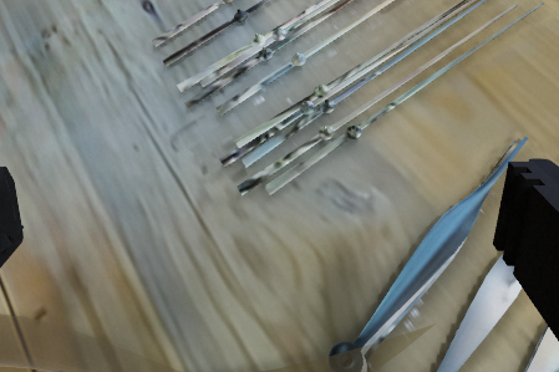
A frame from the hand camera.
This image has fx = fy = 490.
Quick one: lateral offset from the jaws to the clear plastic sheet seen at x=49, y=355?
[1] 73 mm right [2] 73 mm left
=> [2] 73 mm left
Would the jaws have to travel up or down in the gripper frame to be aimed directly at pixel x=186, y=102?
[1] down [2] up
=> [1] down
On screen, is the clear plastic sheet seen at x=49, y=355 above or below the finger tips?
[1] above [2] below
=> [2] below
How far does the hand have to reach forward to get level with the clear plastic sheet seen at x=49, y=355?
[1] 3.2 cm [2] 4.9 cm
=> [2] 4.9 cm
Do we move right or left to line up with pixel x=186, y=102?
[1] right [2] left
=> [2] left
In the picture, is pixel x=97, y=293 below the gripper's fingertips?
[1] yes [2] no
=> [1] yes
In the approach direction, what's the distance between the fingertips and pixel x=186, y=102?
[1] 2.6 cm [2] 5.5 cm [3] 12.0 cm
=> [3] 12.0 cm
